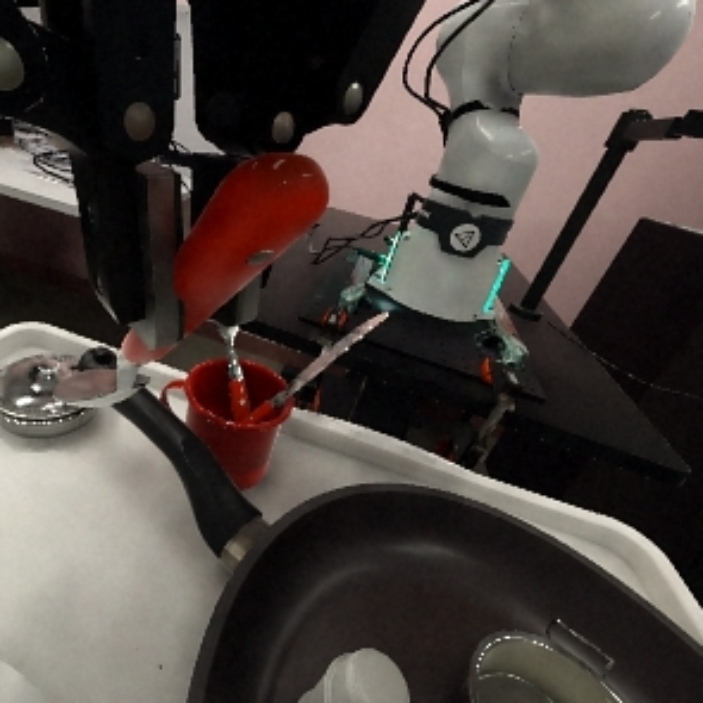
spatial distance the spot at [191, 451] to the red-handled utensil at [249, 222]:
240 mm
the red-handled utensil at [249, 222] depth value:
54 mm
the spot at [187, 160] behind the spot at [518, 361] (depth):
127 mm
the spot at [270, 246] depth (from camera):
63 mm
which farther the spot at [191, 451] vs the spot at [227, 258]:
the spot at [191, 451]
